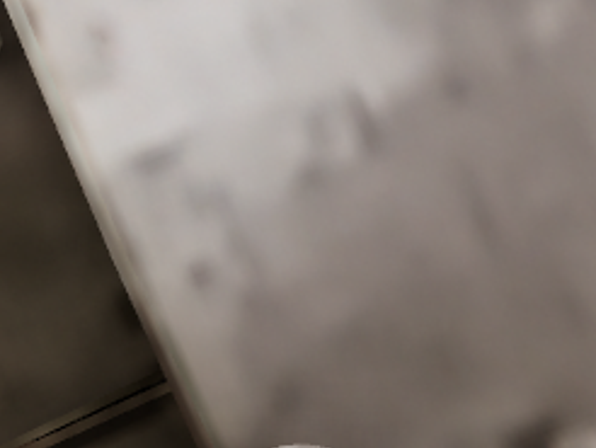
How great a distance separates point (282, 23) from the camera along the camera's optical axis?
9.1cm

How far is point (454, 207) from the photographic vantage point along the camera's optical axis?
90 mm

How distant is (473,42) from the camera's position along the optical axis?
91 millimetres

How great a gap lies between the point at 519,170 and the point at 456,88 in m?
0.010

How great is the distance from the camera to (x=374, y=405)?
0.292ft

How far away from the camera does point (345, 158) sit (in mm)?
90

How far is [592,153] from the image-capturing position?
9.0cm

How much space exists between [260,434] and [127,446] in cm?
2.8

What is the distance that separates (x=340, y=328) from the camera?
0.089 metres

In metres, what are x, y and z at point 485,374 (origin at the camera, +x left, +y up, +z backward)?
(-0.019, -0.015, -0.089)

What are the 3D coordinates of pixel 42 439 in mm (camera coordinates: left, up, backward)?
(32, -27, -112)

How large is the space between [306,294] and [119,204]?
21 millimetres

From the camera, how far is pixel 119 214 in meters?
0.089

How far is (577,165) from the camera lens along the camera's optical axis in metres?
0.090

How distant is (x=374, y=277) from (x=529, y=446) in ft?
0.075

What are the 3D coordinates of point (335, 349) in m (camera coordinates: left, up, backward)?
(-0.004, -0.013, -0.089)
